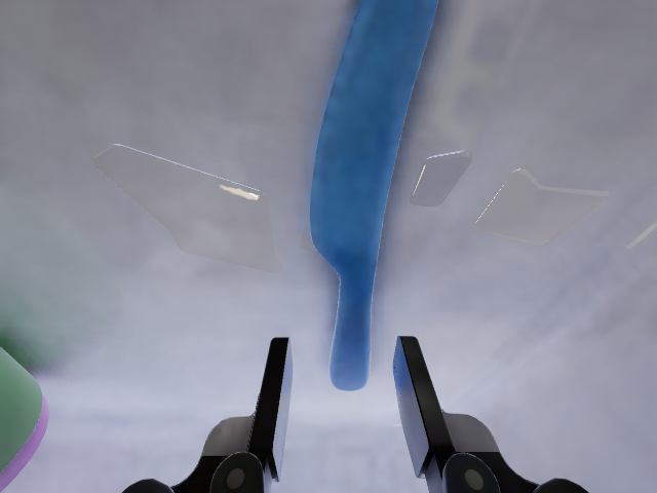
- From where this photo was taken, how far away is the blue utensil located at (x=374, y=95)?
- 62 millimeters
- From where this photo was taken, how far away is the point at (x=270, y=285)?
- 112 millimeters
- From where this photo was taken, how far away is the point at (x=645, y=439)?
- 96 millimeters
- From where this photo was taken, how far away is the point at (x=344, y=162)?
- 74 millimeters
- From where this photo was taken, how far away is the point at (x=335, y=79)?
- 62 millimeters
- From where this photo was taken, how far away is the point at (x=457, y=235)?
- 96 millimeters
